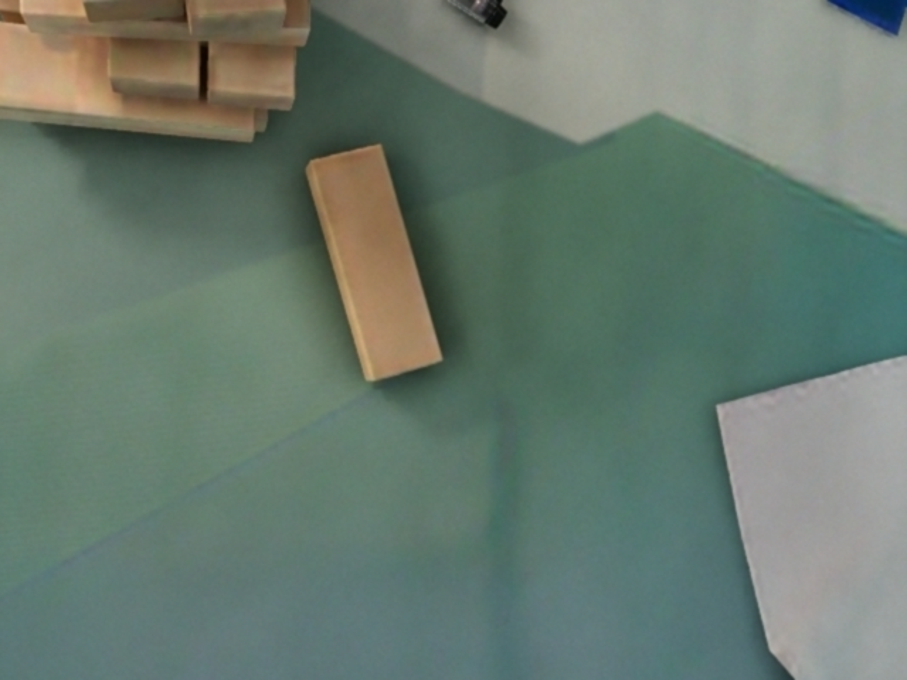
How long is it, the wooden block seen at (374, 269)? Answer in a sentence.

The physical length of the wooden block seen at (374, 269) comes to roughly 7.5 cm.

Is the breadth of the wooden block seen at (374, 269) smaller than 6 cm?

yes

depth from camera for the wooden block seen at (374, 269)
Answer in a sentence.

In this image, the depth of the wooden block seen at (374, 269) is roughly 31.6 cm.

